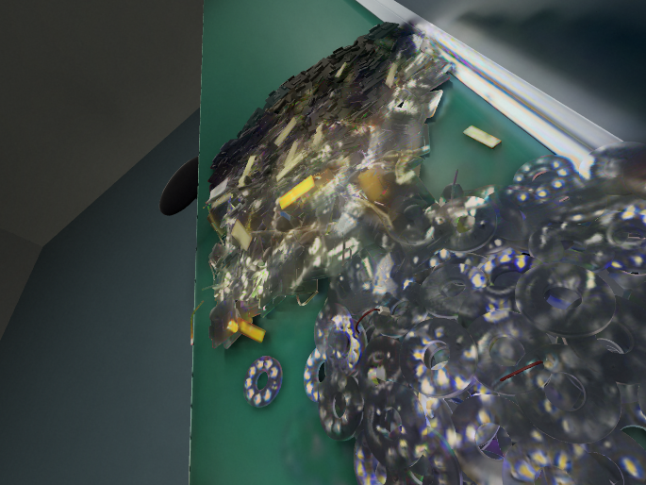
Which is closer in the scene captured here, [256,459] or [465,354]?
[465,354]

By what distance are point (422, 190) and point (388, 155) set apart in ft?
0.174

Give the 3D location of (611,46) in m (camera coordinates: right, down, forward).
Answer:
(0.234, -0.159, 0.289)

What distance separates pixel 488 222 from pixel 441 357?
87mm

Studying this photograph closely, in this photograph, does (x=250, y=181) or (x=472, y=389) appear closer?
(x=472, y=389)

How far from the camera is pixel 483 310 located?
0.656ft

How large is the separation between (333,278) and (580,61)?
0.275m

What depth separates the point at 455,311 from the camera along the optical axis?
0.674ft

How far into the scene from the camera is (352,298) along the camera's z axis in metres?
0.268

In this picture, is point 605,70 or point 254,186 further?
point 254,186

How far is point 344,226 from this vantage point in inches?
11.80

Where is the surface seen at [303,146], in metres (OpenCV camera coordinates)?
(-0.024, -0.114, 0.428)

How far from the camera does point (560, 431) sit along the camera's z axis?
160 millimetres

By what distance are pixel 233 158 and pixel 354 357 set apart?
396mm

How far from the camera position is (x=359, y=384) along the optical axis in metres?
0.227

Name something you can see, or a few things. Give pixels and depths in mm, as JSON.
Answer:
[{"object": "dark grey ring", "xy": [586, 426], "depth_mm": 157}]

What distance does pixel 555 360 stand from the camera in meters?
0.167

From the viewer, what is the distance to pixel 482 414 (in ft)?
0.585
